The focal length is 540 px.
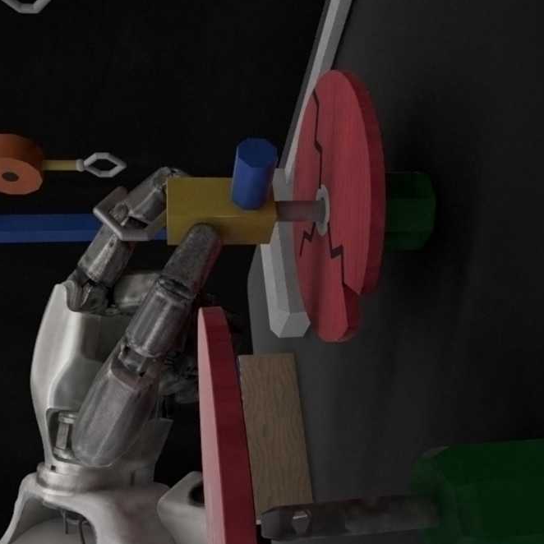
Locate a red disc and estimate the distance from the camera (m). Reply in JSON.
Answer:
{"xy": [231, 459], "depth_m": 0.103}

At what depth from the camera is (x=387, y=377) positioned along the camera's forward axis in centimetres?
31.1

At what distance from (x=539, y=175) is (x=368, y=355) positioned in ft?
0.593

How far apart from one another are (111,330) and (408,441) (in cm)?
16.7

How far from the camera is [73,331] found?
0.267 m

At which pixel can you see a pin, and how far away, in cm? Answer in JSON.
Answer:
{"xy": [261, 169], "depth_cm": 21.4}

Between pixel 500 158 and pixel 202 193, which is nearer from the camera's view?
pixel 500 158

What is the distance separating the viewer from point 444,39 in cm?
23.9

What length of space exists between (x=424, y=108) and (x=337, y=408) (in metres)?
0.234

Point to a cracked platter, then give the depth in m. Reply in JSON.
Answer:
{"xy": [343, 252], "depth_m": 0.227}

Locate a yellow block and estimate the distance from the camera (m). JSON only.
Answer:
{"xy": [251, 227], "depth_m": 0.242}

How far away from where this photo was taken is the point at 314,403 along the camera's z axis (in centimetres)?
47.2

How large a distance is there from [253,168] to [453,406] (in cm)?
13.5

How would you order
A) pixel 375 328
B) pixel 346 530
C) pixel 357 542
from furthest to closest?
pixel 357 542, pixel 375 328, pixel 346 530

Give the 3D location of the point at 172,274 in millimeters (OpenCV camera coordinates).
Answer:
(-42, 1, 223)

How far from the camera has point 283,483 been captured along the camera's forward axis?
484 millimetres

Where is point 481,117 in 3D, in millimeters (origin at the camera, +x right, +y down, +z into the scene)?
(81, -60, 213)

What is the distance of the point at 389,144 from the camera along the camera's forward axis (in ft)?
0.984

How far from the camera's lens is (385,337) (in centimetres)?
31.1

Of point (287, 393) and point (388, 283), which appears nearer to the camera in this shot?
point (388, 283)

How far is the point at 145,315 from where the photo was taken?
22.5cm
